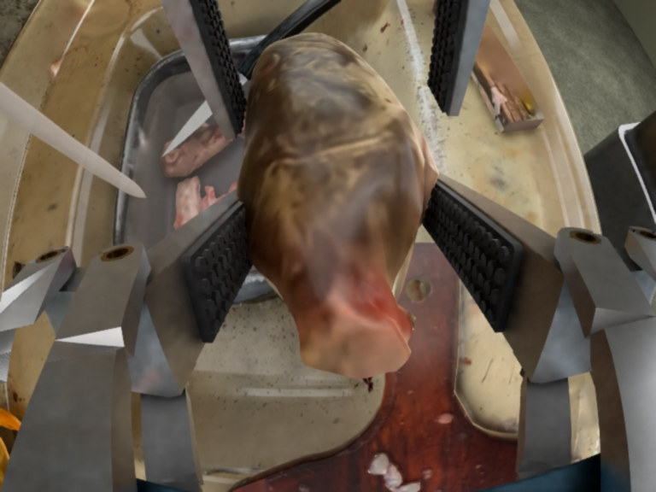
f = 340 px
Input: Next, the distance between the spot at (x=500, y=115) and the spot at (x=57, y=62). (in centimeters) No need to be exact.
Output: ~52 centimeters
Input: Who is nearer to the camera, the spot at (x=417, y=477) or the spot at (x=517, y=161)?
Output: The spot at (x=417, y=477)
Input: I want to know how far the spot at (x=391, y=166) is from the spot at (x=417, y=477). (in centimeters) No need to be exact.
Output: ~20 centimeters
